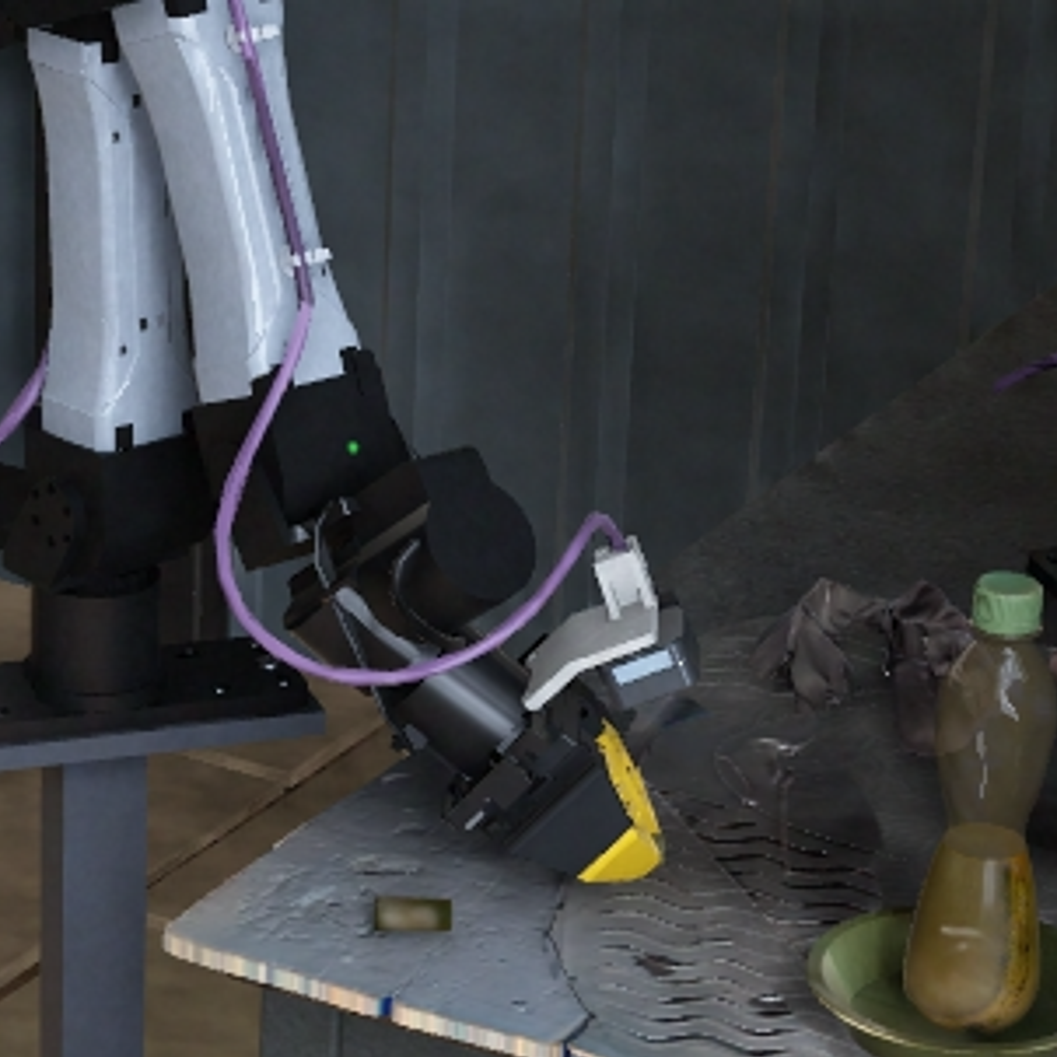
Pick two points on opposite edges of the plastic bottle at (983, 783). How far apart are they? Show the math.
Physical size ≈ 17.5 cm
Edges: (967, 1028), (994, 634)
Apparent size = √((994 − 967)² + (1028 − 634)²) = 395 px
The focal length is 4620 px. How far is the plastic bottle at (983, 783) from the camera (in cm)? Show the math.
Depth = focal length × physical size / apparent size = 4620 × 17.5 / 395 = 204.7 cm
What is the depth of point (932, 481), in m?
2.593
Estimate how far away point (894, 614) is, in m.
2.344
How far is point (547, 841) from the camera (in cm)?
207.8
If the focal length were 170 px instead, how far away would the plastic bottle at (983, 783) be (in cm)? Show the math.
Depth = focal length × physical size / apparent size = 170 × 17.5 / 395 = 7.5 cm
